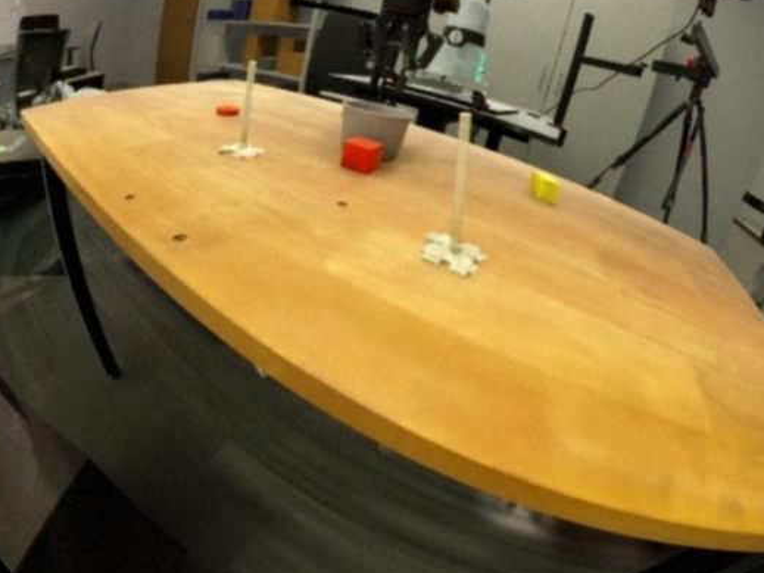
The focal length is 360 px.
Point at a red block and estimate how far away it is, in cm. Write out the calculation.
Location: (355, 161)
Opposite edges: (343, 151), (381, 160)
Size in the image = √((381 − 343)² + (160 − 151)²) = 39 px
Physical size ≈ 4.2 cm
Depth = focal length × physical size / size in the image = 360 × 4.2 / 39 = 38.8 cm
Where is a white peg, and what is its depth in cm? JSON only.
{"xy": [248, 152], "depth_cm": 34.2}
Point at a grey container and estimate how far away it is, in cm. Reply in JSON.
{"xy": [387, 133], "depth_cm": 39.0}
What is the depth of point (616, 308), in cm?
24.4
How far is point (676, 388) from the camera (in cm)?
17.2
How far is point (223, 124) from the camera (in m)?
0.429
